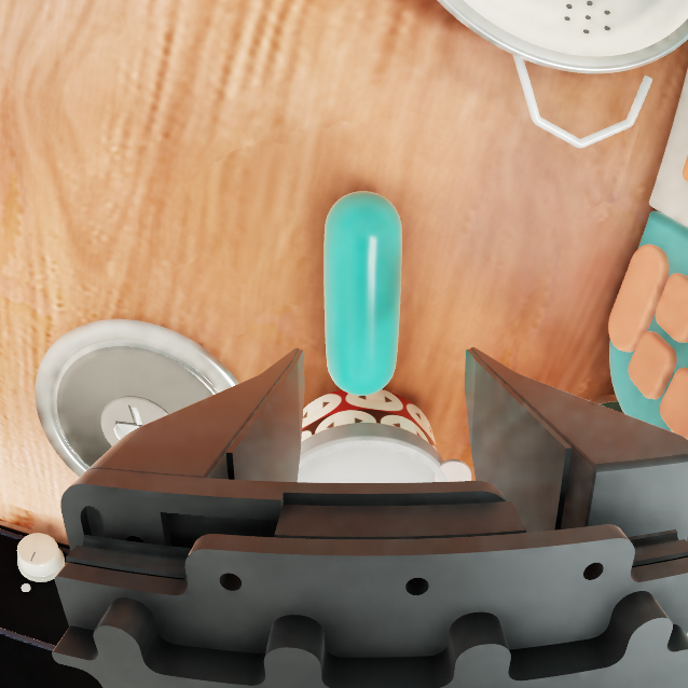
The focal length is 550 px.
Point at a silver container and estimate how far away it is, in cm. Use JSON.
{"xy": [596, 8], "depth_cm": 14.0}
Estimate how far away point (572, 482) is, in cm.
7.8
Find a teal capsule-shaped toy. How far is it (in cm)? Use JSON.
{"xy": [360, 368], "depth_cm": 18.2}
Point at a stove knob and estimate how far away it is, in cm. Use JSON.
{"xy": [35, 558], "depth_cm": 22.0}
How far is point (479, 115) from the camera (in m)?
0.175
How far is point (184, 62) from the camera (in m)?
0.163
